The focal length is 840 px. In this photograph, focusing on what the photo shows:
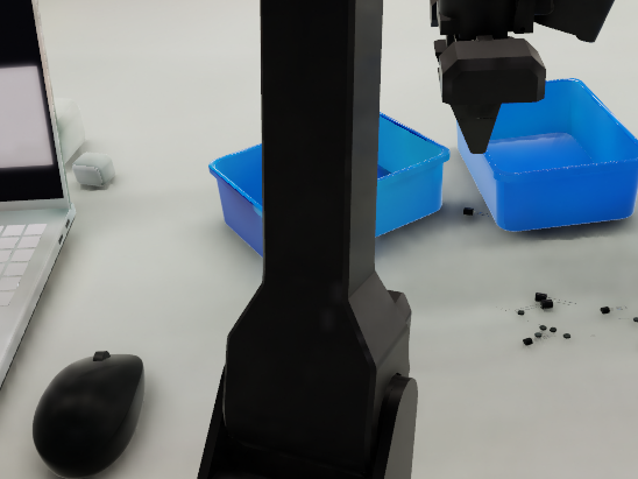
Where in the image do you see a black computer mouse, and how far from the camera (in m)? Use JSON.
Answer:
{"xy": [79, 427], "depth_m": 0.485}

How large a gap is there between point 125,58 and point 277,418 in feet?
2.758

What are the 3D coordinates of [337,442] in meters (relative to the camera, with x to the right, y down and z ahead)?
(0.007, 0.084, 0.350)

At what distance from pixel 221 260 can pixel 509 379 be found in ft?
0.833

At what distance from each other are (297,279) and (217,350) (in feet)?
0.832

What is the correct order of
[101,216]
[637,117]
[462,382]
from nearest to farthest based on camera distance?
[462,382] → [101,216] → [637,117]

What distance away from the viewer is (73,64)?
1099 millimetres

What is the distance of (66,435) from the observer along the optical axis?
48.3 cm

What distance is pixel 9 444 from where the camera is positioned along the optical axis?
0.523 meters

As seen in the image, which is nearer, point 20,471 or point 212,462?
point 212,462

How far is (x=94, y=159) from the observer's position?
0.796 m

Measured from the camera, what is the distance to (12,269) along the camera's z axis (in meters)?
0.647

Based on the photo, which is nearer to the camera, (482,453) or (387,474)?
(387,474)

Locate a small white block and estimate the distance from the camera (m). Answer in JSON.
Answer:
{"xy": [99, 167], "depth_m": 0.788}

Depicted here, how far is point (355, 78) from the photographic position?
1.026ft

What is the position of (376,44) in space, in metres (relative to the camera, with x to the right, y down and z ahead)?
(0.023, -0.076, 0.329)

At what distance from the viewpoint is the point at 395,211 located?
682 millimetres

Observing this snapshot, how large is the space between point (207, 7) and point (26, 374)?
81.4 centimetres

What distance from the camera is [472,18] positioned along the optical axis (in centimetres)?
55.2
